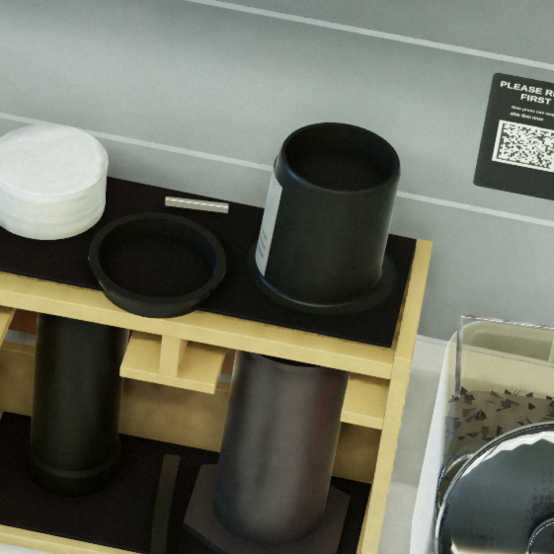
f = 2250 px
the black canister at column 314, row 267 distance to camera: 1.20 m
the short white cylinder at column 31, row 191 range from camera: 1.22 m
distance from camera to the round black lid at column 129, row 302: 1.20 m
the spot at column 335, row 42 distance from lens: 1.25 m
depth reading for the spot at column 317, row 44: 1.25 m
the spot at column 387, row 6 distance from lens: 1.23 m
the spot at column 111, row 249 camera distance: 1.24 m
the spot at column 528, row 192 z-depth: 1.28 m
